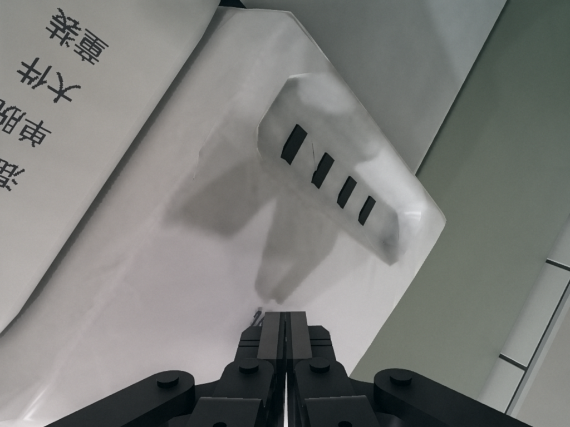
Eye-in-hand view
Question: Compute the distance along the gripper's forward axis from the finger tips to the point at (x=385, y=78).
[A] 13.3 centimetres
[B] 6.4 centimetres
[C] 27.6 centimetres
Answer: [B] 6.4 centimetres

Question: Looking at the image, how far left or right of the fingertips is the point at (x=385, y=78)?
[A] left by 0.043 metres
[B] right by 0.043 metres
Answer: [B] right by 0.043 metres

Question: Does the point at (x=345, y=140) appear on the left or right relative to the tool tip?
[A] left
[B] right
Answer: [B] right

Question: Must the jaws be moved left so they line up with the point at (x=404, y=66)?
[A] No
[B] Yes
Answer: [A] No

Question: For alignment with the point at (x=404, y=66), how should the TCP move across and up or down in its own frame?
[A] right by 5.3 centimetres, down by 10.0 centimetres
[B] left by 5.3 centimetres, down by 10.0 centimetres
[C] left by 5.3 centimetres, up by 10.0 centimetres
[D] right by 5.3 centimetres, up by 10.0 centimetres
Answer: [D] right by 5.3 centimetres, up by 10.0 centimetres

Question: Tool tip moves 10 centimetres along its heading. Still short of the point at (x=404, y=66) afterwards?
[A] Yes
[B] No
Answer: [B] No

